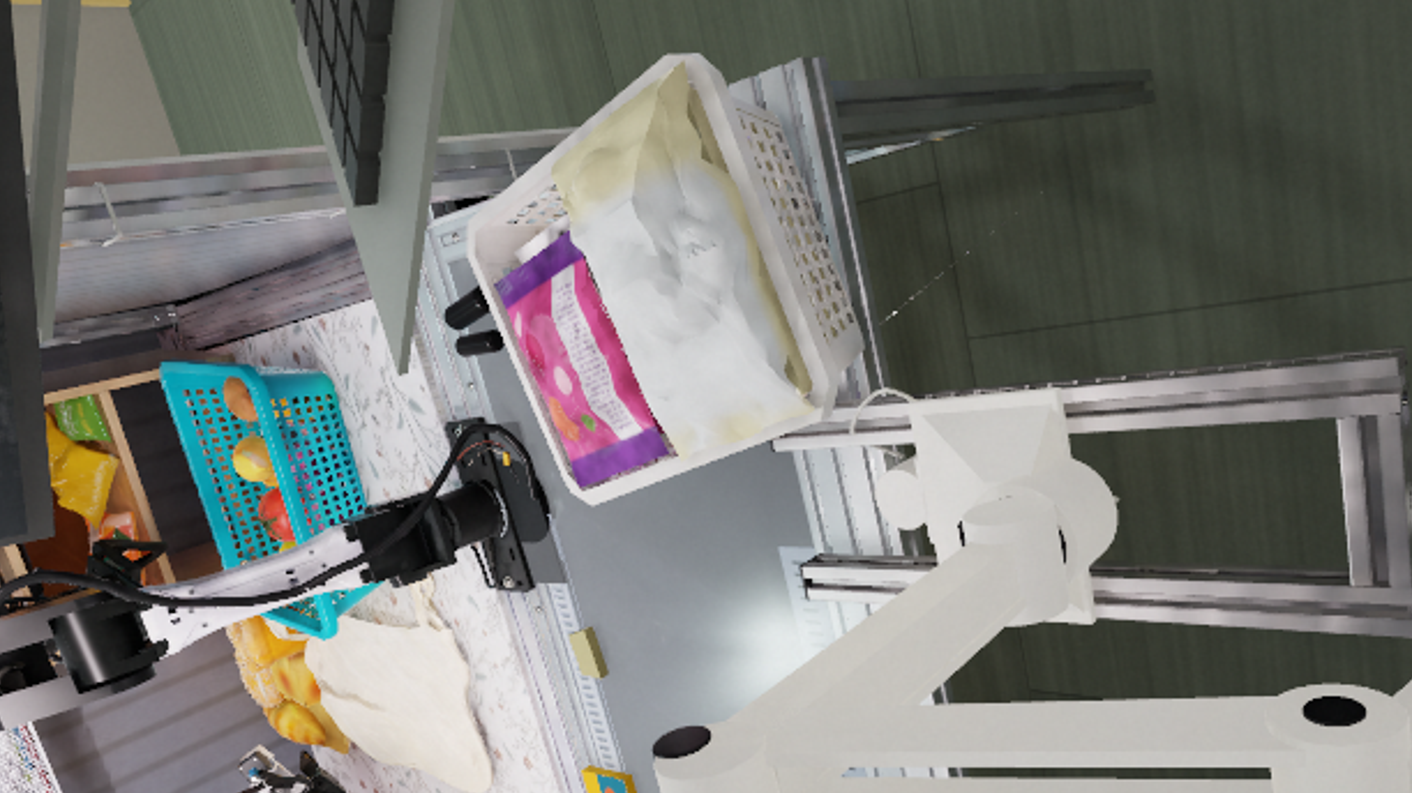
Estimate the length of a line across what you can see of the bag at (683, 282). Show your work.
Real size ≈ 22.6 cm
Edge pixels: (612, 113), (748, 437)
Size in the image = sqrt((748 - 612)^2 + (437 - 113)^2) = 351 px
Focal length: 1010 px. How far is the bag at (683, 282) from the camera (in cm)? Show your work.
Distance = focal length * real size / size in the image = 1010 * 22.6 / 351 = 65.0 cm
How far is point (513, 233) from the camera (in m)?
0.83
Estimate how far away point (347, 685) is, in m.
1.43
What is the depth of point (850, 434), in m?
0.74
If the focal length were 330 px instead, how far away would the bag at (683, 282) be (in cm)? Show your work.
Distance = focal length * real size / size in the image = 330 * 22.6 / 351 = 21.2 cm
